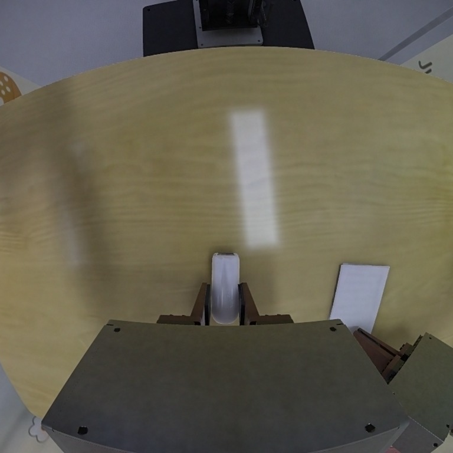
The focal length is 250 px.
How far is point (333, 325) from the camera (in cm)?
12.9
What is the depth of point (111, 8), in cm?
81.6
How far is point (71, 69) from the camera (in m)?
0.87
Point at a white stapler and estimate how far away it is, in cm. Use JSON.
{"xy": [222, 308], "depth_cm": 20.1}
